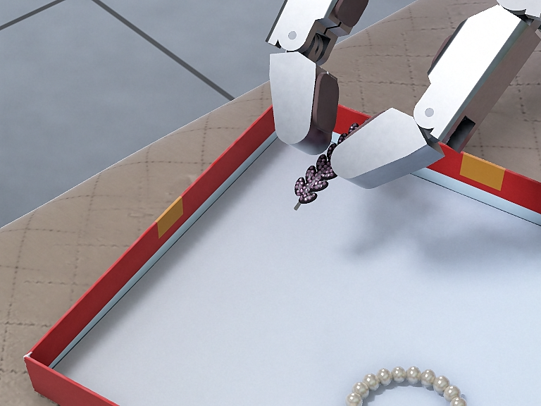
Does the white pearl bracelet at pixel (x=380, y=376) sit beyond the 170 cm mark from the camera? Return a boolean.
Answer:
False
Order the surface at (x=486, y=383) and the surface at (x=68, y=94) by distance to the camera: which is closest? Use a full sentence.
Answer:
Comparing the surface at (x=486, y=383) with the surface at (x=68, y=94), the nearer to the camera is the surface at (x=486, y=383).
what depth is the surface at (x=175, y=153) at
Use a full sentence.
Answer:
The surface at (x=175, y=153) is at a depth of 88.7 cm.
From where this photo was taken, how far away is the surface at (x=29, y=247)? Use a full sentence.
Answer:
Seen from the camera, the surface at (x=29, y=247) lies at a depth of 82.4 cm.
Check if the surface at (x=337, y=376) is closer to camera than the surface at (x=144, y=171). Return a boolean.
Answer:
True
